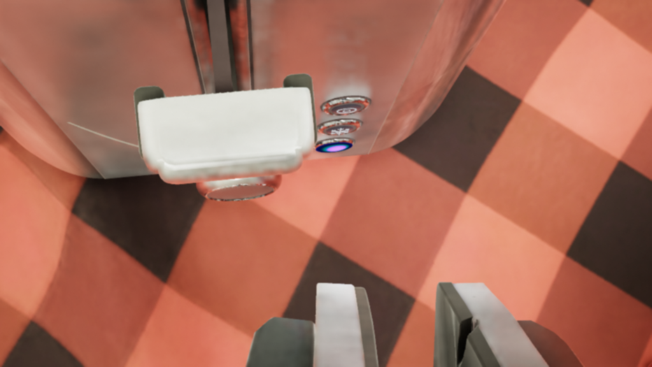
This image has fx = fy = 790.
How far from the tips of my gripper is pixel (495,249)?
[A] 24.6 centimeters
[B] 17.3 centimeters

[B]

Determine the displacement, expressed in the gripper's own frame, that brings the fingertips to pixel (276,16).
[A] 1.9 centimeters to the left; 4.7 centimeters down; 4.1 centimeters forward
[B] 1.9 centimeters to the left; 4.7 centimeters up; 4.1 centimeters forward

[B]

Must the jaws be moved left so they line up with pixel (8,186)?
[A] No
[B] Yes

[B]

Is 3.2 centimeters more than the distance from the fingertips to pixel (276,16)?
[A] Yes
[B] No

[B]

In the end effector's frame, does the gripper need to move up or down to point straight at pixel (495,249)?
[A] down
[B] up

[A]

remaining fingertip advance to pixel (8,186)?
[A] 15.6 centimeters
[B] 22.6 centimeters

[A]

